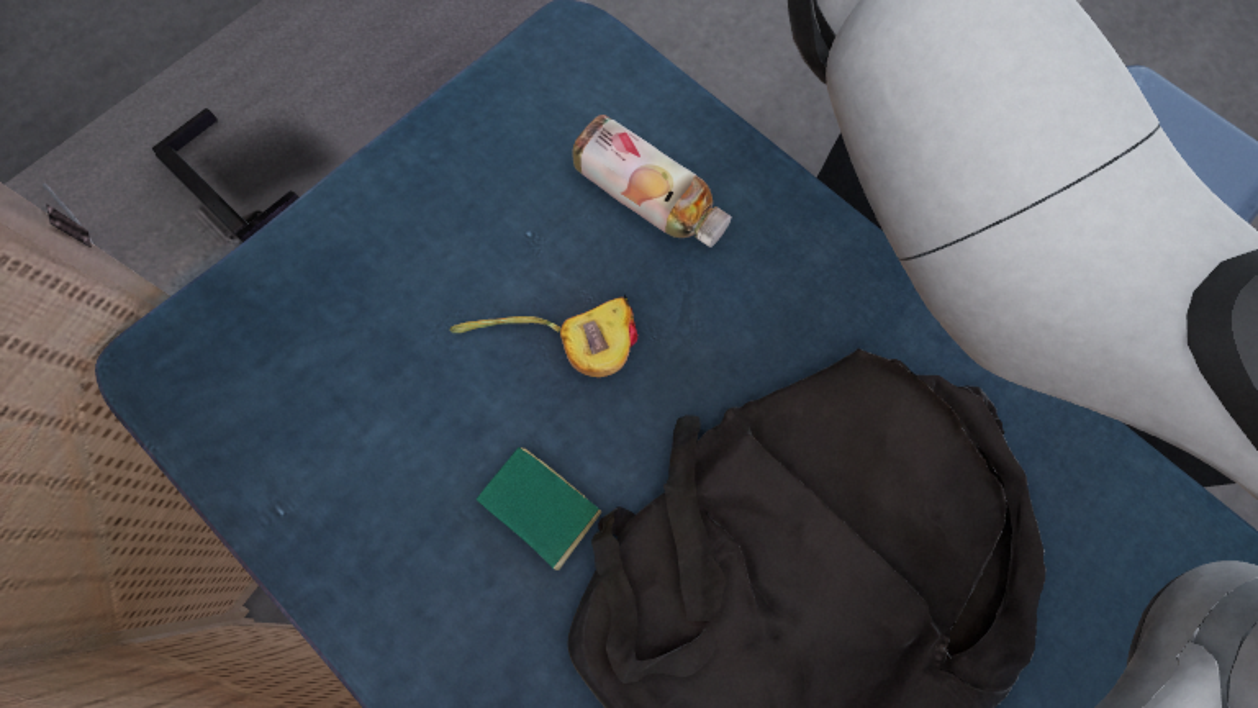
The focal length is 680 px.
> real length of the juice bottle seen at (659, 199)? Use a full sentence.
The longest measurement of the juice bottle seen at (659, 199) is around 161 millimeters.
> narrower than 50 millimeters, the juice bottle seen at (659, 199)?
no
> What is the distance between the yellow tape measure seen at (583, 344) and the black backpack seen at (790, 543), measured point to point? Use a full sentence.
The real-world distance between the yellow tape measure seen at (583, 344) and the black backpack seen at (790, 543) is approximately 273 millimeters.
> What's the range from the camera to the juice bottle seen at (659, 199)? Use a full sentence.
From the viewpoint of this photo, the juice bottle seen at (659, 199) is 698 millimeters away.
